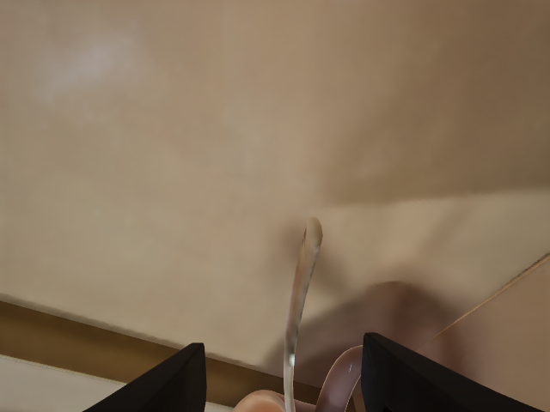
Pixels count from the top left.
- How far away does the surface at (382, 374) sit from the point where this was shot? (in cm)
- 6.0cm
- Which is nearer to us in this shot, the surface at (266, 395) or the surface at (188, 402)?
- the surface at (188, 402)
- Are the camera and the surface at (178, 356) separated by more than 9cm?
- no
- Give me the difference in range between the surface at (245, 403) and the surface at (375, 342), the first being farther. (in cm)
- 9.1cm
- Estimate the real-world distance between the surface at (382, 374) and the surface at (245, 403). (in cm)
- 12.0cm
